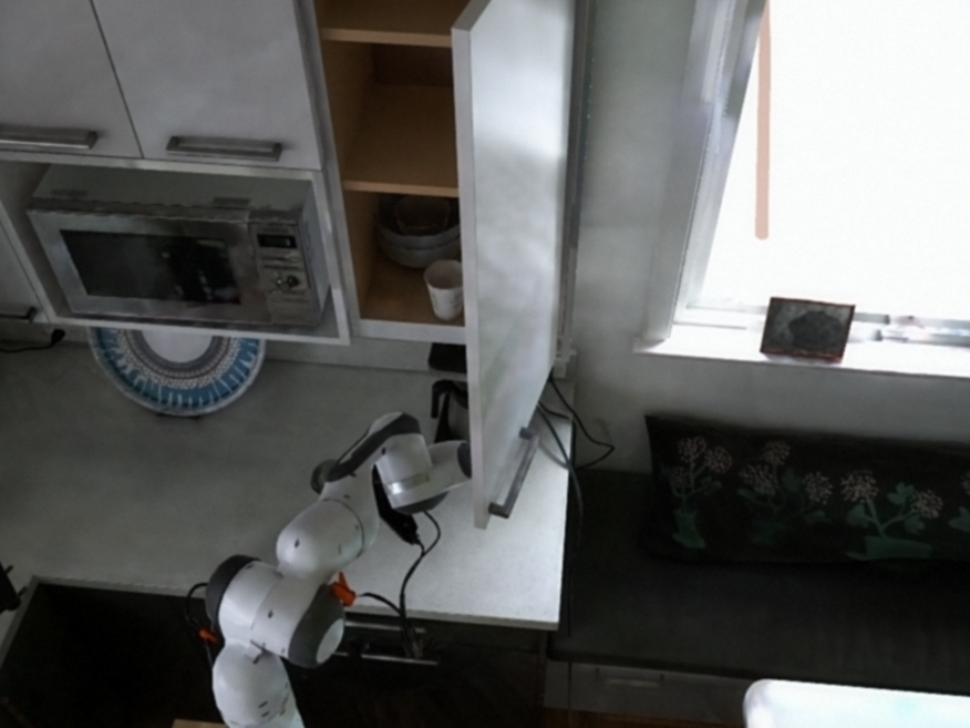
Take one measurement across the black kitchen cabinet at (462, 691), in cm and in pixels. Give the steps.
Physical size ≈ 39.8 cm
Endpoints: (368, 683), (532, 698)
Apparent size = √((532 - 368)² + (698 - 683)²) = 165 px
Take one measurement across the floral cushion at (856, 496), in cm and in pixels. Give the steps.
Physical size ≈ 30.5 cm
Endpoints: (849, 561), (863, 441)
Apparent size = √((863 - 849)² + (561 - 441)²) = 121 px
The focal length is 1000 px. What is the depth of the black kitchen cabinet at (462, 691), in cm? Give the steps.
Depth = focal length × physical size / apparent size = 1000 × 39.8 / 165 = 241.2 cm
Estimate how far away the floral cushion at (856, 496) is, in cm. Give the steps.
Depth = focal length × physical size / apparent size = 1000 × 30.5 / 121 = 252.1 cm
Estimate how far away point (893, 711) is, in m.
2.102
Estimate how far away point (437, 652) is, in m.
2.241
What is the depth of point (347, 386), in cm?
246.0
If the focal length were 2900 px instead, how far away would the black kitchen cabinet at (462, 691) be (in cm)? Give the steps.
Depth = focal length × physical size / apparent size = 2900 × 39.8 / 165 = 699.5 cm
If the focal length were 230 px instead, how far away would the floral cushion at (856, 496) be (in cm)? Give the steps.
Depth = focal length × physical size / apparent size = 230 × 30.5 / 121 = 58.0 cm
